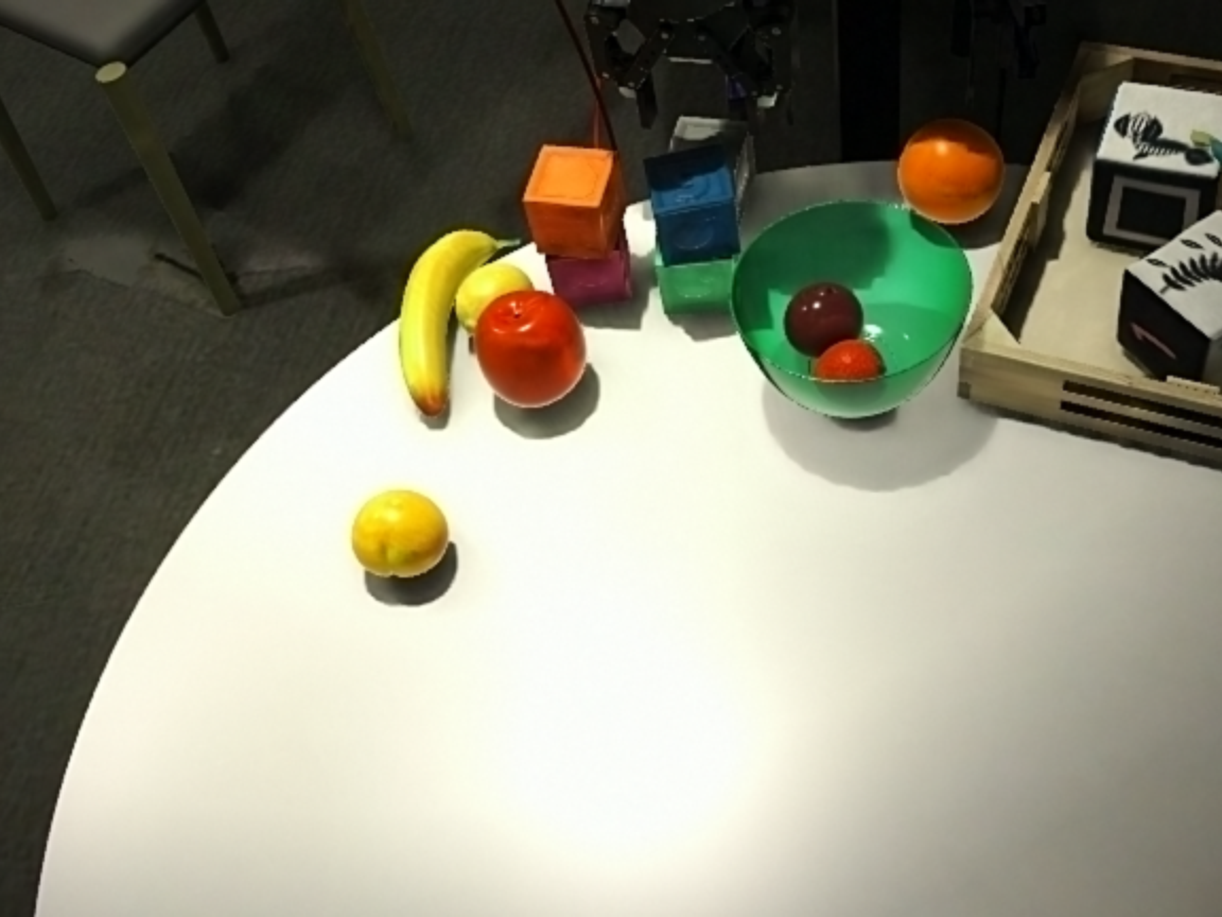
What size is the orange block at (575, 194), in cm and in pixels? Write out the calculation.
Physical size: about 7.4 cm
Opposite edges: (570, 256), (579, 148)
Apparent size = sqrt((579 - 570)^2 + (256 - 148)^2) = 108 px
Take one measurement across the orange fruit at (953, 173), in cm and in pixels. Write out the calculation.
Physical size: about 7.3 cm
Opposite edges: (914, 134), (988, 208)
Apparent size = sqrt((988 - 914)^2 + (208 - 134)^2) = 105 px
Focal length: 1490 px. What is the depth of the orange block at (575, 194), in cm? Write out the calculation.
Depth = focal length * physical size / apparent size = 1490 * 7.4 / 108 = 102.1 cm
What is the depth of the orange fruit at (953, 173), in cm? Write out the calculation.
Depth = focal length * physical size / apparent size = 1490 * 7.3 / 105 = 103.6 cm
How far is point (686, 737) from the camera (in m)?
0.877
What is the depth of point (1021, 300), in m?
1.018
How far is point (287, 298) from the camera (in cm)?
219.9
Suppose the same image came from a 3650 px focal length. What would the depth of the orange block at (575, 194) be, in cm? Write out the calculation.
Depth = focal length * physical size / apparent size = 3650 * 7.4 / 108 = 250.1 cm
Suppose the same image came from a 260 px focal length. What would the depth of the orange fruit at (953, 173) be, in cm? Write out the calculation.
Depth = focal length * physical size / apparent size = 260 * 7.3 / 105 = 18.1 cm
